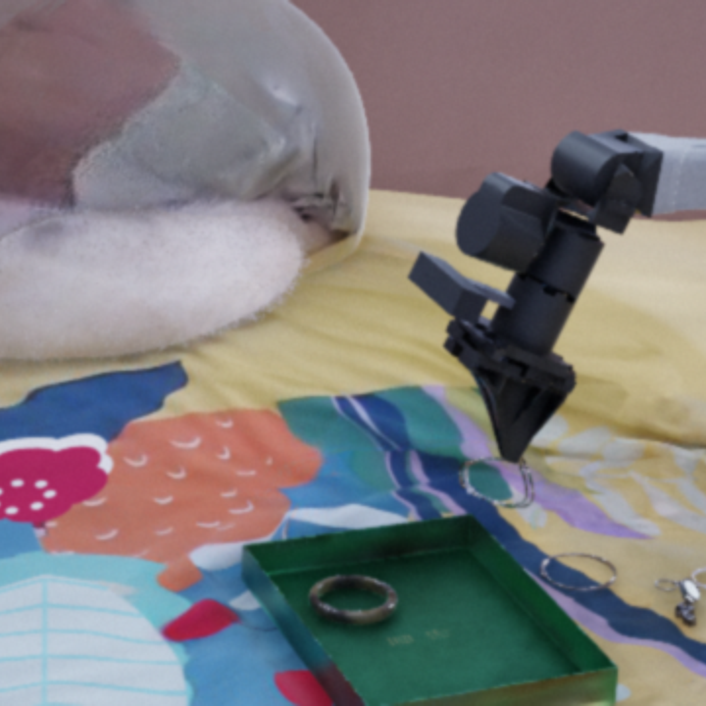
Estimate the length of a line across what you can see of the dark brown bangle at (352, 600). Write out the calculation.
Actual size ≈ 7.5 cm
Edges: (307, 600), (396, 600)
Size in pixels = 396 - 307 = 89 px
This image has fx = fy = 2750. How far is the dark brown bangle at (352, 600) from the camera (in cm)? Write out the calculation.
Depth = focal length × actual size / size in pixels = 2750 × 7.5 / 89 = 231.7 cm
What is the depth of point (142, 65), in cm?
258.9
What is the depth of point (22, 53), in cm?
260.6
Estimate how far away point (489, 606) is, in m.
2.360
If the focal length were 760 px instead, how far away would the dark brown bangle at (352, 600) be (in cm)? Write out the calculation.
Depth = focal length × actual size / size in pixels = 760 × 7.5 / 89 = 64.0 cm
